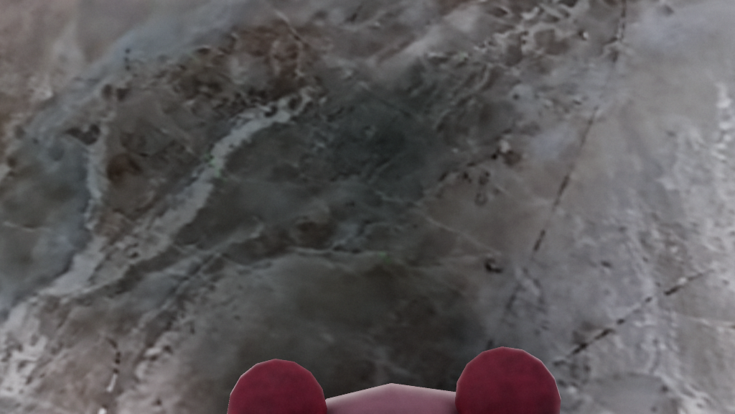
1. If I'm looking through this camera, how far away is pixel (118,230)?
(A) 7.1 cm
(B) 51.5 cm
(C) 13.8 cm
(D) 26.7 cm
(C)
2. depth from camera for pixel (76,401)
(A) 13.3 cm
(B) 6.4 cm
(C) 57.5 cm
(D) 27.6 cm
(A)
3. I want to know how far pixel (703,306) is from the camera.
(A) 53.4 cm
(B) 25.9 cm
(C) 12.5 cm
(D) 110.3 cm
(C)
